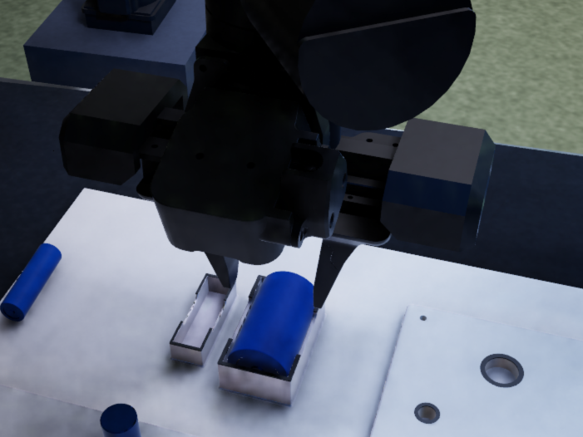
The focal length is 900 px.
How far into the scene is the blue rod at x=46, y=259, counting from the camera? 0.519 meters
How much farther off is the point at x=576, y=84 than the point at x=374, y=332? 1.744 meters
Depth to the point at x=97, y=427, please. 0.432 meters
Judging from the image, how far is the large blue cylinder at x=279, y=313 from the blue rod at x=46, y=259? 0.149 meters
How far from the point at x=49, y=294 is the point at x=204, y=410? 0.125 meters
